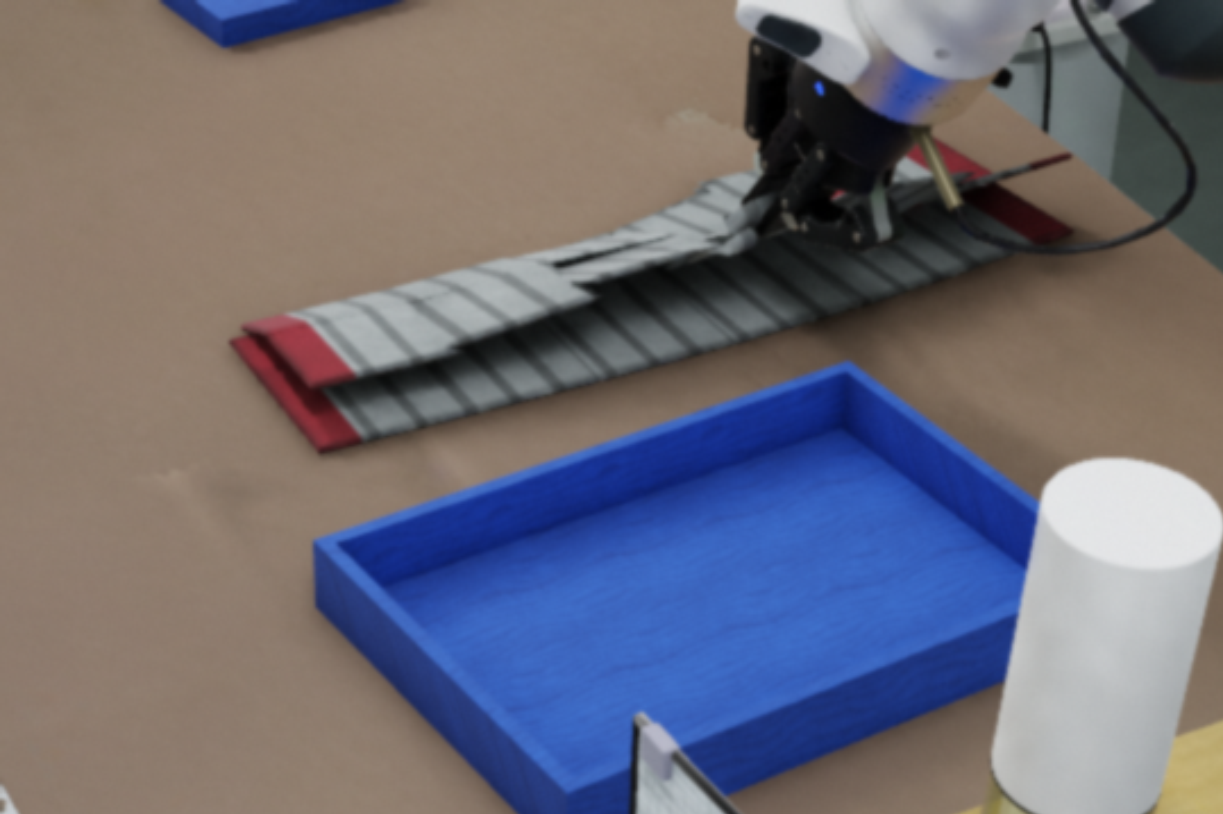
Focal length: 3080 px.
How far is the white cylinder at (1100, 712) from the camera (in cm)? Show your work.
Real size ≈ 5.9 cm
Edges: (1003, 691), (1175, 728)
Size in the image = √((1175 - 1003)² + (728 - 691)²) = 176 px
Distance from the camera = focal length × real size / size in the image = 3080 × 5.9 / 176 = 103.2 cm
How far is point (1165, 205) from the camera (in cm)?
335.0
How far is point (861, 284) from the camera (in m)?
1.744
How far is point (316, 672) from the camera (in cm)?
143.2
